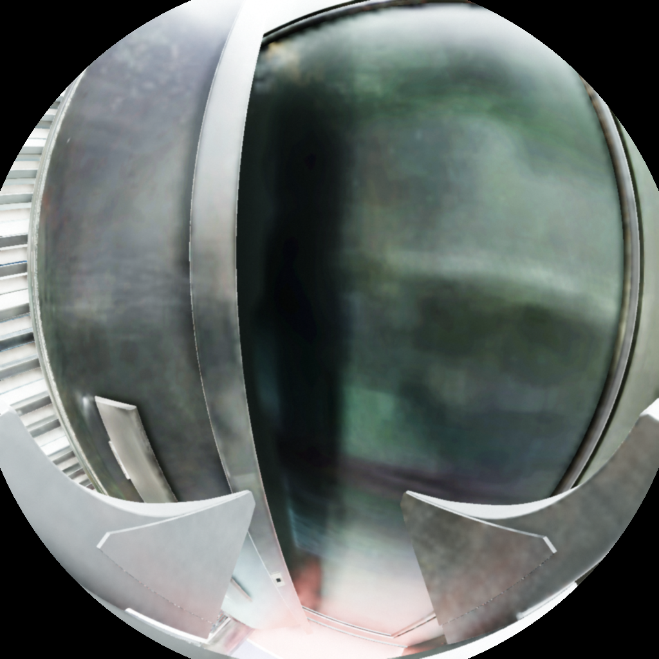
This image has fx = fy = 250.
Between pixel <270, 566> and pixel <399, 215>, the greater distance from the camera belongs to pixel <270, 566>.
In this image, the depth of pixel <388, 185> is roughly 0.13 m.
Pixel <257, 305> is at a depth of 0.19 m.
Between pixel <321, 533> and pixel <398, 372>, the one more in the foreground is pixel <398, 372>.
The distance separating pixel <398, 372> and pixel <321, 533> is roughly 0.24 m.
Pixel <388, 185> lies at a distance from pixel <365, 432> of about 0.17 m.
The 3D distance between pixel <257, 305> and pixel <270, 566> comes to 0.25 m.
